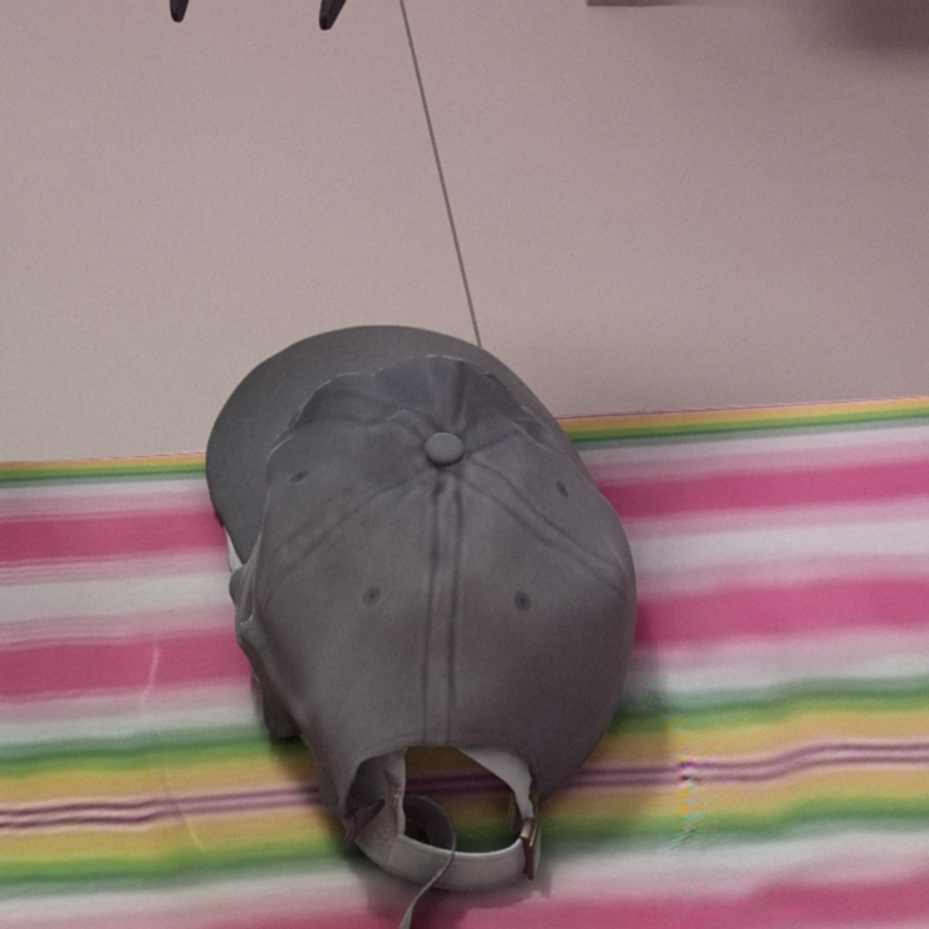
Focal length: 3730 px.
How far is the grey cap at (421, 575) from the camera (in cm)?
144.1
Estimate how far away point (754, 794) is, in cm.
144.0
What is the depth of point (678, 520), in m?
1.540
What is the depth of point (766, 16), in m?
2.629
